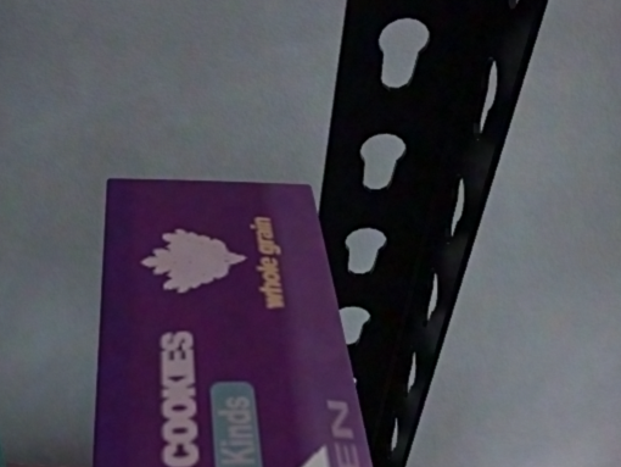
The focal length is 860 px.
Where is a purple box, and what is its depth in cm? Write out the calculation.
Location: (244, 448)
Opposite edges: (95, 406), (358, 406)
Size in pixels = 358 − 95 = 263 px
True size ≈ 4.5 cm
Depth = focal length × true size ÷ size in pixels = 860 × 4.5 ÷ 263 = 14.7 cm
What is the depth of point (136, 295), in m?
0.162
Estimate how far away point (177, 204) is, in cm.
18.2
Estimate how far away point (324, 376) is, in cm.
15.2
